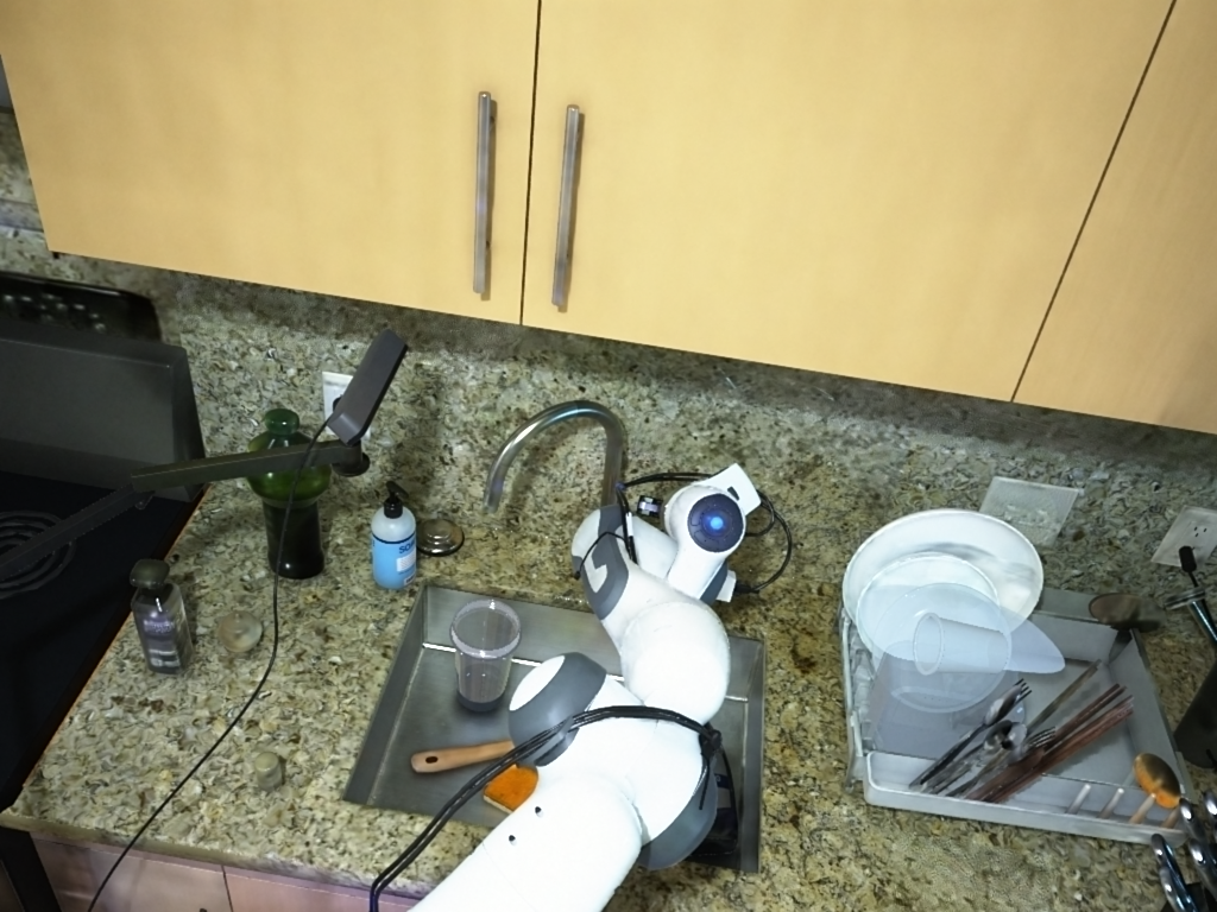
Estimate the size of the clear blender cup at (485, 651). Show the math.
Physical size ~ 17.7 cm
Endpoints: (485, 598), (485, 711)
Size in the image = 711 - 598 = 113 px
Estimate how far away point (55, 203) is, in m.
1.179
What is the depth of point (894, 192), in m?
1.050
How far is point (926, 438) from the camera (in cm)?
157.9
